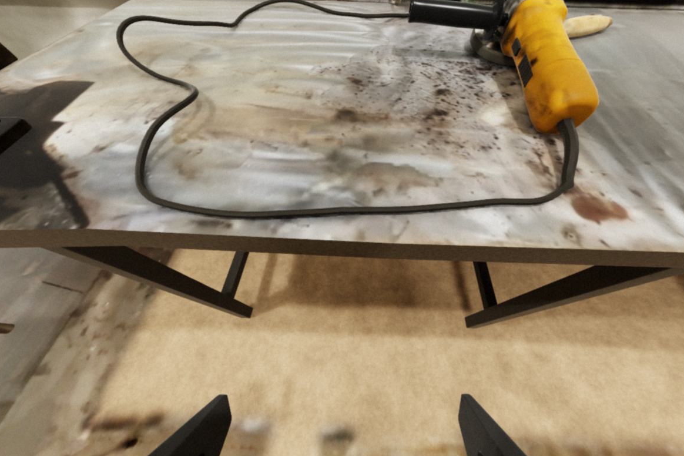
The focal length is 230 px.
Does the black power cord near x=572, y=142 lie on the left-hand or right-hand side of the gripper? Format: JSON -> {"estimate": "right"}
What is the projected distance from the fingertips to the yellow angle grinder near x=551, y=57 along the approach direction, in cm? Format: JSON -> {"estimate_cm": 26.3}
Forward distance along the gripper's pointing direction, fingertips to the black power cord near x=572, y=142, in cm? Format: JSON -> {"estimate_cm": 20.9}
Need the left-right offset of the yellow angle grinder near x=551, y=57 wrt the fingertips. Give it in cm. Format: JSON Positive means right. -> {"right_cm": 24.5}
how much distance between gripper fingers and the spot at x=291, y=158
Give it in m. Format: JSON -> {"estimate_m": 0.247}
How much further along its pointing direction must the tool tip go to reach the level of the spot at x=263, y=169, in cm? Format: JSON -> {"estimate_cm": 20.4}
